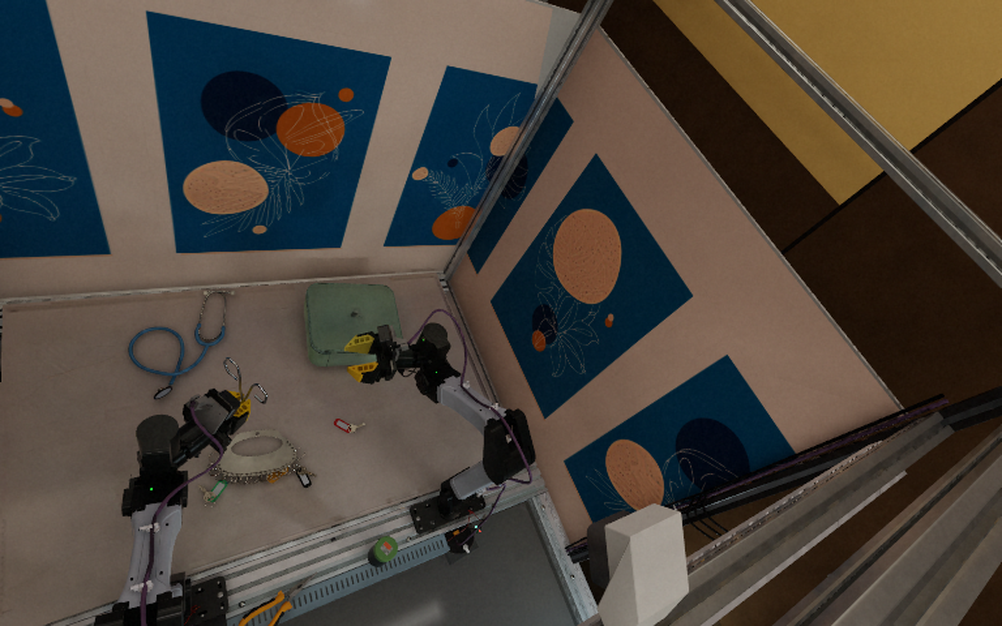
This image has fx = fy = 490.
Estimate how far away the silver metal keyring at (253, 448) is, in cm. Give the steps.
Actual span: about 11.2 cm
Endpoints: (253, 430), (253, 476)
Apparent span = 476 - 430 = 46 px
Depth = focal length * actual span / apparent span = 490 * 11.2 / 46 = 119.3 cm
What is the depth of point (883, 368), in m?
0.808
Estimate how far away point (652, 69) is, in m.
1.115
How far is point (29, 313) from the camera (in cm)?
113.3
